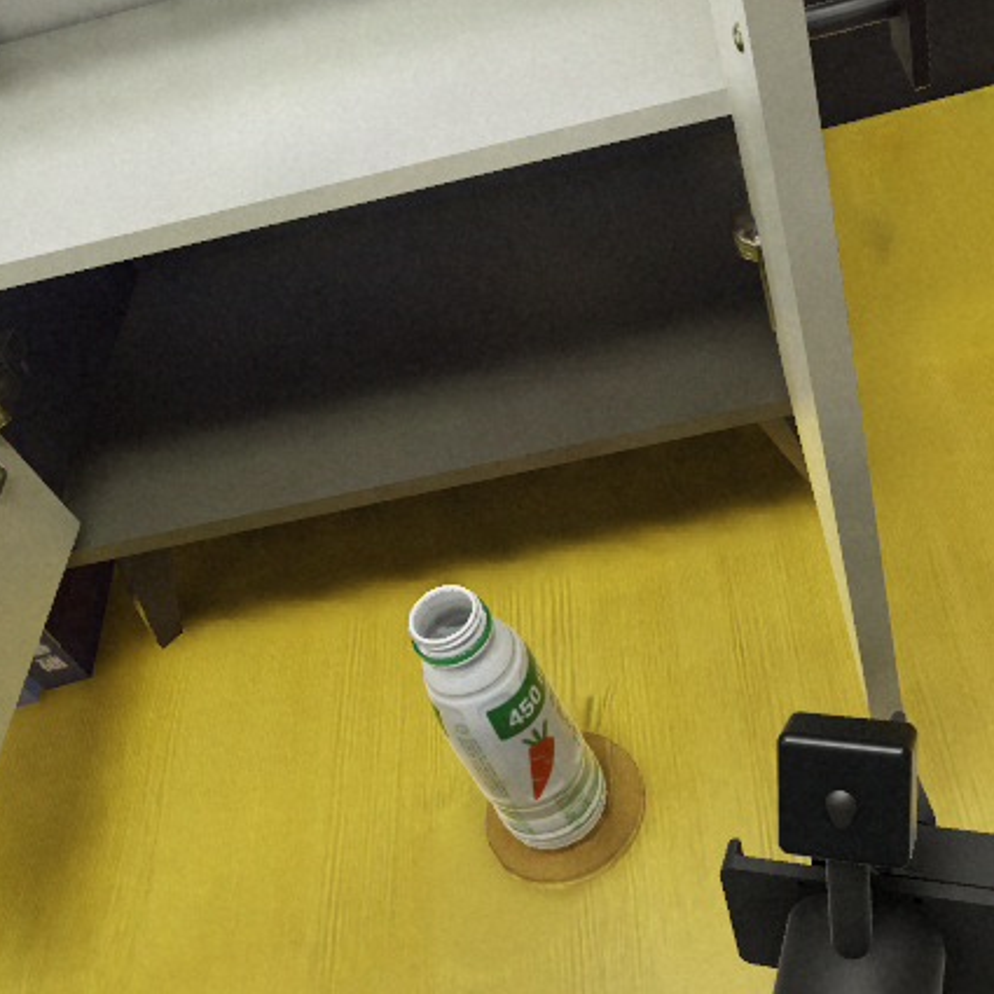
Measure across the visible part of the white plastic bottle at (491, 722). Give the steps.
Real size ≈ 5.9 cm
Edge pixels: (451, 746), (551, 687)
Apparent size = √((551 − 451)² + (746 − 687)²) = 116 px
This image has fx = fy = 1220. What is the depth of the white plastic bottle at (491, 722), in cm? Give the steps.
Depth = focal length × real size ÷ apparent size = 1220 × 5.9 ÷ 116 = 62.1 cm
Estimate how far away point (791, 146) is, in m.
0.331
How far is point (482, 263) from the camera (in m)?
0.886
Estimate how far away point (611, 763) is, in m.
0.734
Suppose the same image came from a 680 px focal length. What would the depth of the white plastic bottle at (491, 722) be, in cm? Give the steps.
Depth = focal length × real size ÷ apparent size = 680 × 5.9 ÷ 116 = 34.6 cm
